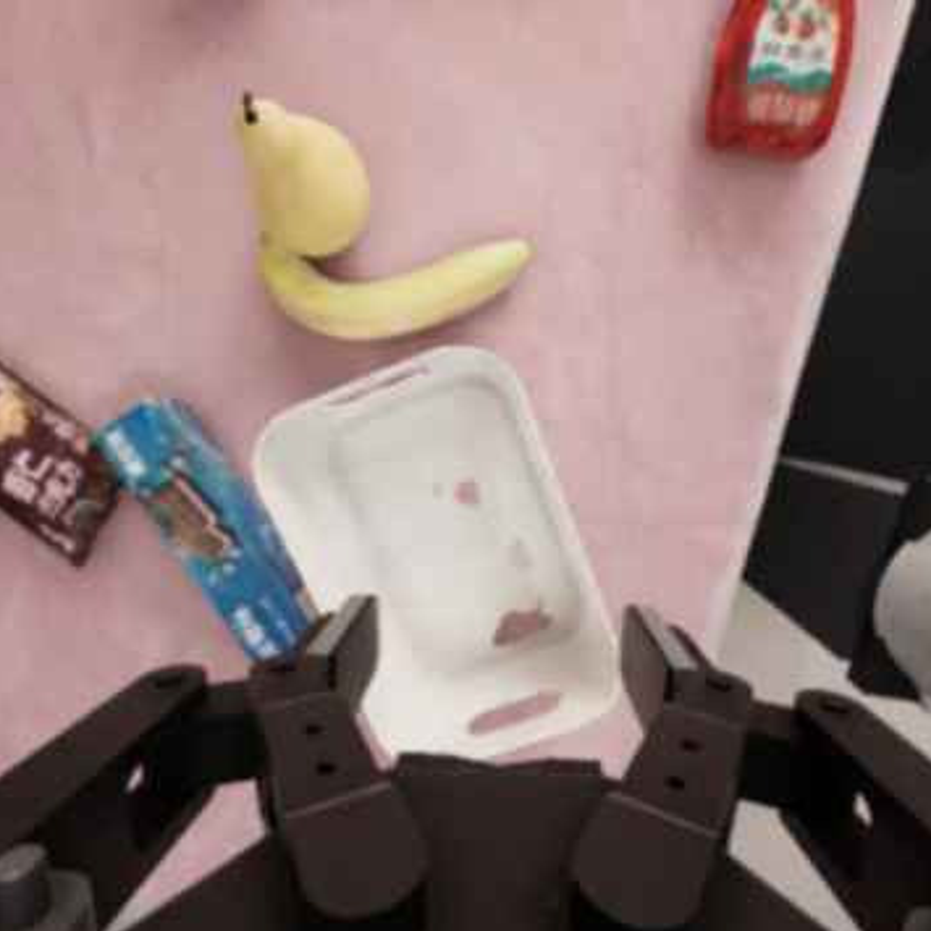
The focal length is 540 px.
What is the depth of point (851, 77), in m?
0.353
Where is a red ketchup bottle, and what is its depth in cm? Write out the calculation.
Location: (780, 95)
Opposite edges: (711, 69), (844, 86)
Size in the image = √((844 - 711)² + (86 - 69)²) = 134 px
Real size ≈ 7.9 cm
Distance from the camera = focal length × real size / size in the image = 540 × 7.9 / 134 = 31.8 cm
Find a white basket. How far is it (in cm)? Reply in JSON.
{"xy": [502, 552], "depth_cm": 42.6}
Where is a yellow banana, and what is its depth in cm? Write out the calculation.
Location: (413, 302)
Opposite edges: (262, 285), (503, 290)
Size in the image = √((503 - 262)² + (290 - 285)²) = 241 px
Real size ≈ 16.1 cm
Distance from the camera = focal length × real size / size in the image = 540 × 16.1 / 241 = 36.1 cm
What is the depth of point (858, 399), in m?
0.931
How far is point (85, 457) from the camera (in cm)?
40.6
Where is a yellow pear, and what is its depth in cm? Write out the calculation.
Location: (326, 169)
Opposite edges: (246, 182), (358, 157)
Size in the image = √((358 - 246)² + (182 - 157)²) = 115 px
Real size ≈ 6.7 cm
Distance from the camera = focal length × real size / size in the image = 540 × 6.7 / 115 = 31.5 cm
